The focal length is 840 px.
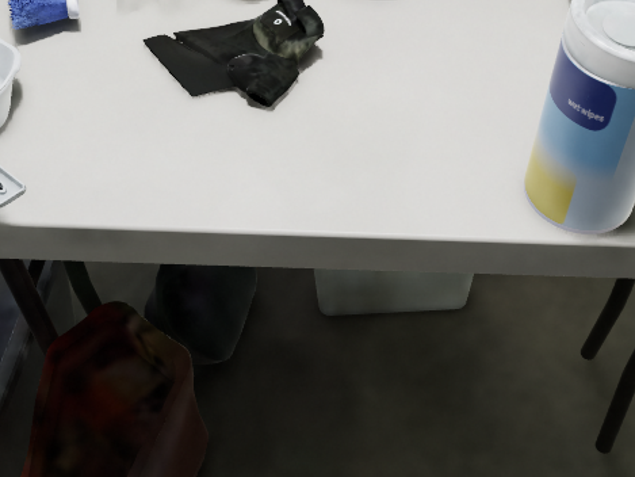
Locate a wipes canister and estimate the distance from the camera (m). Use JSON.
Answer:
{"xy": [572, 183], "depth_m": 0.732}

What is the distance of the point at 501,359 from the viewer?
168.5 centimetres

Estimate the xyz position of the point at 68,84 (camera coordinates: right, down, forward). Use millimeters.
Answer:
(-259, -163, 917)

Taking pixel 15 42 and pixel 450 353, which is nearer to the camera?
pixel 15 42

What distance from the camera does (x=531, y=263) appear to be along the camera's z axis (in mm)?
800

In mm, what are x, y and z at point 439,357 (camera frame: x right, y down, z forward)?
(249, 238, 1694)

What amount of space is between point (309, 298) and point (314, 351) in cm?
12.7

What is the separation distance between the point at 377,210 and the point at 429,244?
0.06 meters

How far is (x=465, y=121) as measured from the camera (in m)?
0.87

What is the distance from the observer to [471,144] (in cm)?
85.3

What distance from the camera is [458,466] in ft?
5.09

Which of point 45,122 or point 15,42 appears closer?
point 45,122

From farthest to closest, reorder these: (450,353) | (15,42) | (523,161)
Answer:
(450,353) > (15,42) > (523,161)

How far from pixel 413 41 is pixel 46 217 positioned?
440 millimetres

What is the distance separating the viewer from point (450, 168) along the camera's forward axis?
2.731 ft

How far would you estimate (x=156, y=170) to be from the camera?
0.84 m

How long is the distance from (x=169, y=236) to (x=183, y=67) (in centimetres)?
22.0

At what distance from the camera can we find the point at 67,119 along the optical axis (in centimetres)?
88.4
